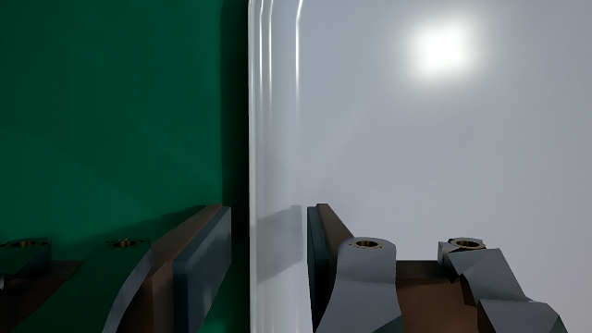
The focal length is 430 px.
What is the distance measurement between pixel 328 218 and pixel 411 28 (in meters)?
0.08

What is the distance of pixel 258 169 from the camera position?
0.487 feet

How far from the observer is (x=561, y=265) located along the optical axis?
0.18 m

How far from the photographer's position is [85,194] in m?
0.15

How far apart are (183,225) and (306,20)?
0.09 meters

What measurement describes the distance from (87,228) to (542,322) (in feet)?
0.46

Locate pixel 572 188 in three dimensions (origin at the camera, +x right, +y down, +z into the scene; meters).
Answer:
(0.114, 0.009, 0.178)

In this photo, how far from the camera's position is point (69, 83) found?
143 millimetres

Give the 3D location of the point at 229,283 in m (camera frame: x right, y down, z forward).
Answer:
(-0.024, 0.043, 0.158)

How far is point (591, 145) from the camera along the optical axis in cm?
17.8

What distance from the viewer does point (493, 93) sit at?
6.62 inches

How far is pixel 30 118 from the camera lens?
142 mm

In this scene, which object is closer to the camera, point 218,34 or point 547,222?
point 218,34

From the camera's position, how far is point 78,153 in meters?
0.14

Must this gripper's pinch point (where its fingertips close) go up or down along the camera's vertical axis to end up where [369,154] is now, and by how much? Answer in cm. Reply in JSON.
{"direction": "up", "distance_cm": 2.8}

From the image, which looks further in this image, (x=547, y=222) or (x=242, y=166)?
(x=547, y=222)

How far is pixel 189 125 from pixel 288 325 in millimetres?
82

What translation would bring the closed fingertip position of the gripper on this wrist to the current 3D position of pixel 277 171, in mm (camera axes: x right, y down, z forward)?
(3, -21, 6)

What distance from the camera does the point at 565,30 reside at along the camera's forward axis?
6.75 inches

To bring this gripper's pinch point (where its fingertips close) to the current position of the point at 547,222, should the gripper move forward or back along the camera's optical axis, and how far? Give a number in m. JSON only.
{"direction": "forward", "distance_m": 0.032}

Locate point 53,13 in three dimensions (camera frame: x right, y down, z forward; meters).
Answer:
(-0.079, -0.050, 0.140)

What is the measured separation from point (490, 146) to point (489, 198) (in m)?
0.02

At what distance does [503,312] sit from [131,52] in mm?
137

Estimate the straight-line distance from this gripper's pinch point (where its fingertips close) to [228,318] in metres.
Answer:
0.04

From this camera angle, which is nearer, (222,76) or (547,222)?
(222,76)
